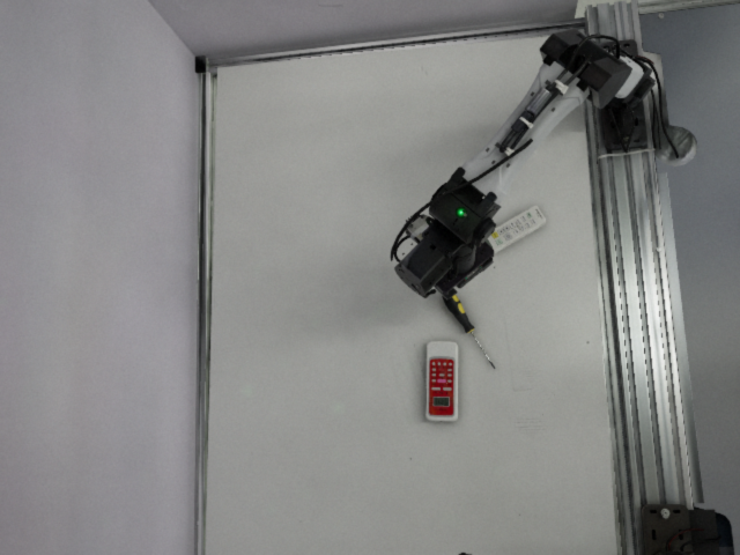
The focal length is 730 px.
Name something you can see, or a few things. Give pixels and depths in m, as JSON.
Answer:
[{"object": "white remote control", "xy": [516, 228], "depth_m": 1.285}]

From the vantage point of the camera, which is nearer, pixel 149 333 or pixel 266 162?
pixel 149 333

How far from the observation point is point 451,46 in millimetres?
1388

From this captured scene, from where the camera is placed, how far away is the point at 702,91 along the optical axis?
128.1 centimetres

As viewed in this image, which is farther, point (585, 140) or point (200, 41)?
point (200, 41)

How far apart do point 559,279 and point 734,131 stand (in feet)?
1.285

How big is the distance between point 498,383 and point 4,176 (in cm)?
82.2

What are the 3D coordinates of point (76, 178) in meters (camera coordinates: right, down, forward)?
(-0.405, -0.137, 1.013)

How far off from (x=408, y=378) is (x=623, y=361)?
14.30 inches

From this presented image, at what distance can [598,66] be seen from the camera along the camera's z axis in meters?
0.881

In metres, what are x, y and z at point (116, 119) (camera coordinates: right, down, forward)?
(-0.394, -0.245, 1.136)

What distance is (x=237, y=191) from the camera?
4.620 feet

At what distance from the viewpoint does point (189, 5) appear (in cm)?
130.3

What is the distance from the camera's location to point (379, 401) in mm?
1290

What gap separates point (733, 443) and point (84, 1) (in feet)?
3.950

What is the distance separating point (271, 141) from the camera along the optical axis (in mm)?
1415

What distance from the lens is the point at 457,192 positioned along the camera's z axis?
937 millimetres
